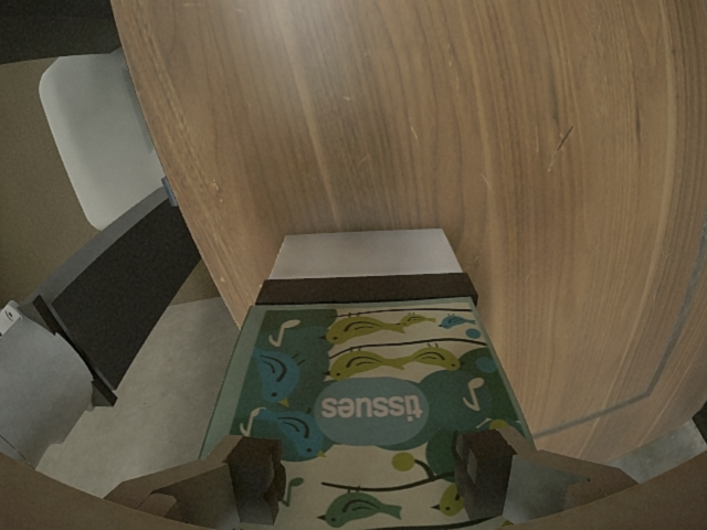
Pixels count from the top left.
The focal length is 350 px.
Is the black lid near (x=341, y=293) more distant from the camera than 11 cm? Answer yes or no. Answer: Yes
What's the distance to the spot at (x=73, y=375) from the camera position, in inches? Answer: Its depth is about 11.8 in.
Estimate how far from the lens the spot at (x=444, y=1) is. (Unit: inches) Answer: Looks like 6.3 in.
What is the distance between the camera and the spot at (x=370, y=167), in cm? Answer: Looks like 21.7 cm.
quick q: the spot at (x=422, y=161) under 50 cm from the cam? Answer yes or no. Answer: Yes
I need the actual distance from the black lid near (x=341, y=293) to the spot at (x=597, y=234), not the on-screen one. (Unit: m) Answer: About 0.217 m.
